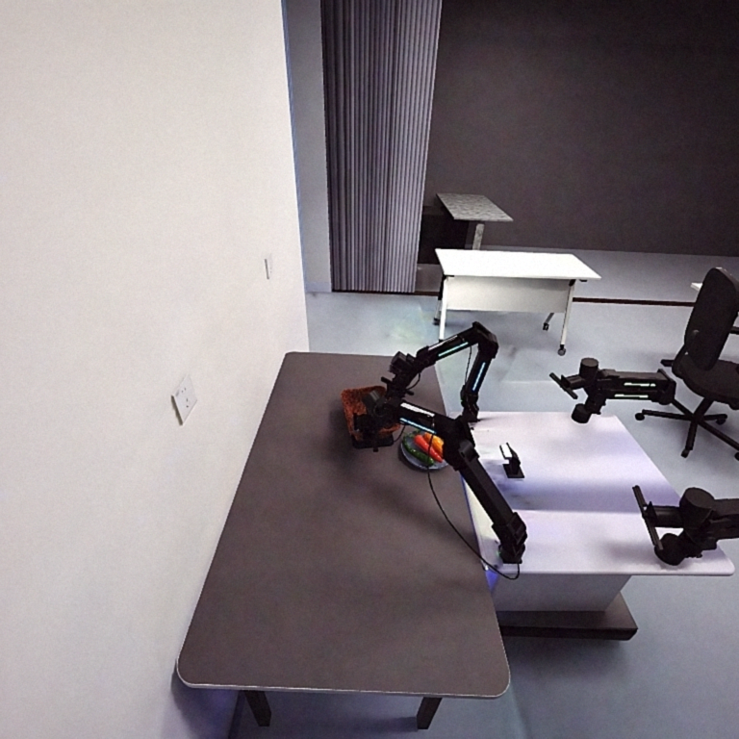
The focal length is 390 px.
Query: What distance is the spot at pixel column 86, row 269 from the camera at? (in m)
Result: The depth is 0.593 m.
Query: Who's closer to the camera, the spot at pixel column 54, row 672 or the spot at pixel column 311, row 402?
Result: The spot at pixel column 54, row 672, it seems.
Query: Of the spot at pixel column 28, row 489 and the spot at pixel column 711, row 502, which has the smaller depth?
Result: The spot at pixel column 28, row 489, by the look of it.
